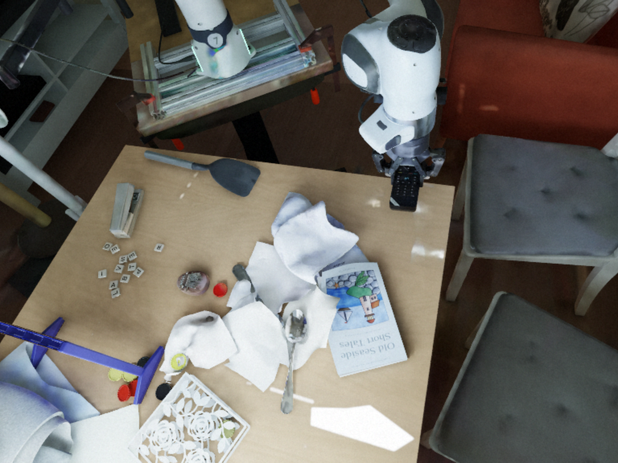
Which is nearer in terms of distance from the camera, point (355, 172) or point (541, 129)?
point (541, 129)

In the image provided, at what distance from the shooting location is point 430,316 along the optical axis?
29.36 inches

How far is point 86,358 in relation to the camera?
2.038 feet

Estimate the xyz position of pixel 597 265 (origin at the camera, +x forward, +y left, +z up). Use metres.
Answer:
(1.082, -0.813, -0.096)

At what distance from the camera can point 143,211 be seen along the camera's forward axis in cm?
100.0

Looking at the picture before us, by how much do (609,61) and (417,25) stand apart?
92.3cm

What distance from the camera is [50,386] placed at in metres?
0.79

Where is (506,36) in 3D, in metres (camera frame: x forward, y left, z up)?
(1.166, -0.596, 0.588)

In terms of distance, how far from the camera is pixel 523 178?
1.14 m

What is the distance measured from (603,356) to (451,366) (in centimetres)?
55.4

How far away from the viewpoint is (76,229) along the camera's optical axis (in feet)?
3.31

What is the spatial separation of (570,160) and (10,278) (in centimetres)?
236.2

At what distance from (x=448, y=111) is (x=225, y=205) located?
37.60 inches

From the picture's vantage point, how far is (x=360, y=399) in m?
0.70

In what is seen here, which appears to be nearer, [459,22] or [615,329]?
[615,329]

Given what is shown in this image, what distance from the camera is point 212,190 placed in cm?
99.5

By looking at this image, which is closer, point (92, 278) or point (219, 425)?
point (219, 425)
